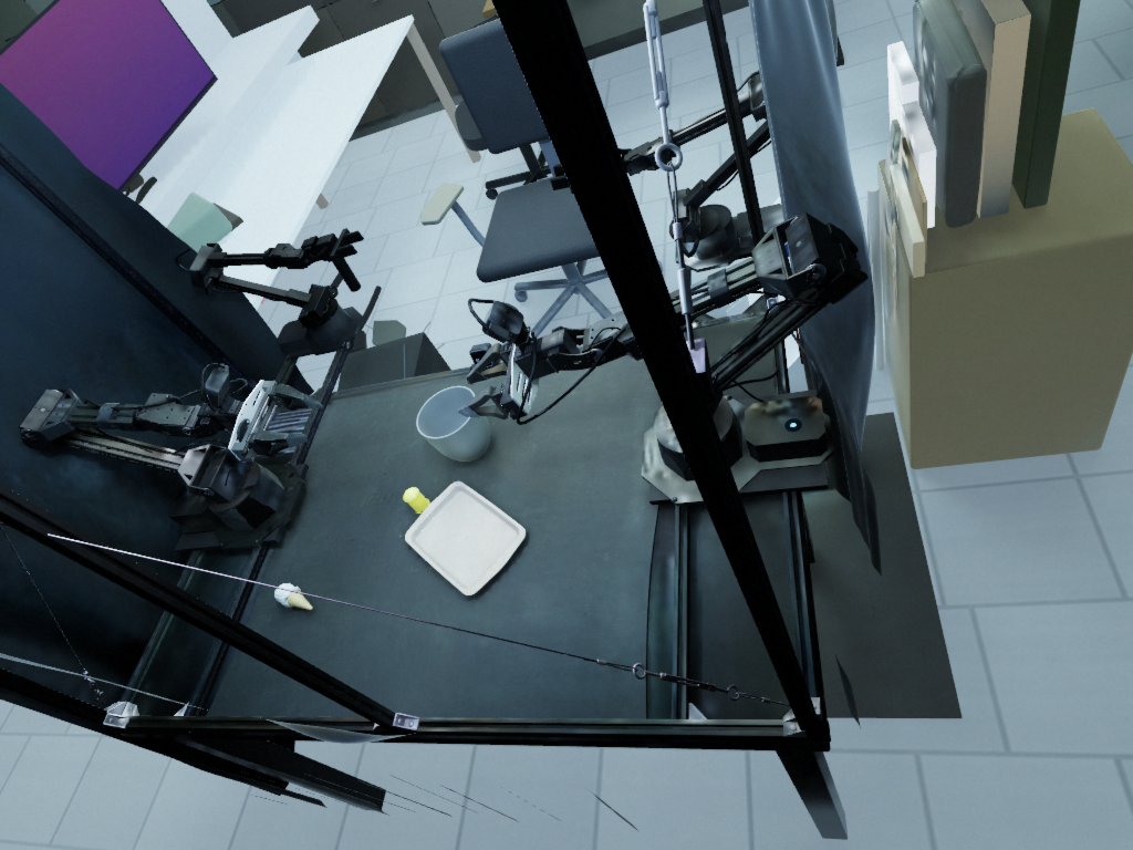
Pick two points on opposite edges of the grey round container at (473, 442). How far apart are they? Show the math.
True size: about 14.7 cm
Edges: (431, 397), (485, 451)
Size in the image = sqrt((485 - 431)^2 + (451 - 397)^2) = 76 px
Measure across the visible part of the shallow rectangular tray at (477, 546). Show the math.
True size: about 14.9 cm
Edges: (437, 569), (493, 504)
Size in the image = sqrt((493 - 437)^2 + (569 - 504)^2) = 86 px
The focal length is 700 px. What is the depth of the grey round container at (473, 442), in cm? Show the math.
Depth = focal length * true size / size in the image = 700 * 14.7 / 76 = 135.4 cm
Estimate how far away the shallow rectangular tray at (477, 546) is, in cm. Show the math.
Depth = focal length * true size / size in the image = 700 * 14.9 / 86 = 121.3 cm
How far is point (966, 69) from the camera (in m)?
1.153
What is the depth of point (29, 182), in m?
1.239
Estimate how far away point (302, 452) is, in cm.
154.8
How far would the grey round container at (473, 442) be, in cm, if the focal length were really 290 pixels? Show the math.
Depth = focal length * true size / size in the image = 290 * 14.7 / 76 = 56.1 cm
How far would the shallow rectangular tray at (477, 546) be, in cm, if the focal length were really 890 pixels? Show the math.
Depth = focal length * true size / size in the image = 890 * 14.9 / 86 = 154.2 cm
